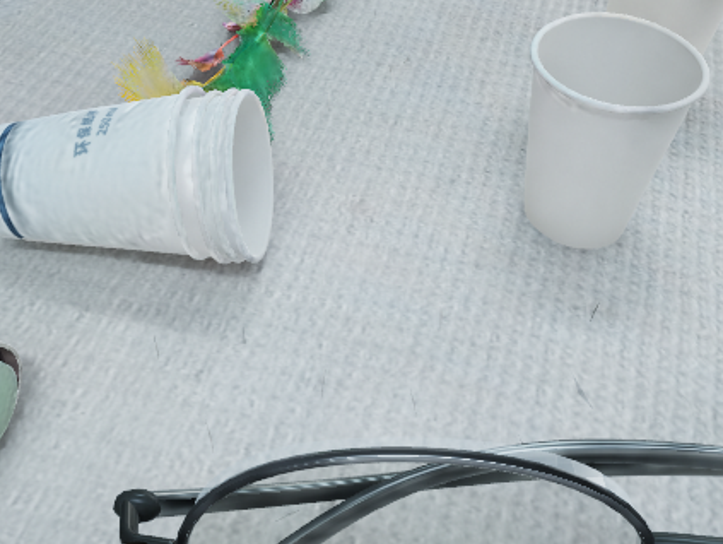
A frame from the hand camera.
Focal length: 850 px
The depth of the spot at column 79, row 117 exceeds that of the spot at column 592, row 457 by 0.252 metres.
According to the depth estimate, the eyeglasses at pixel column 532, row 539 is 0.090 metres from the camera.
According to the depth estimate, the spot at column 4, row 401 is 0.311 metres from the camera.
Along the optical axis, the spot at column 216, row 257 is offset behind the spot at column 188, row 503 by 0.253 metres.
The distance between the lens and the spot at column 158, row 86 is 0.438 metres.
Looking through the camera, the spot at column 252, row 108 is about 0.383 metres away.
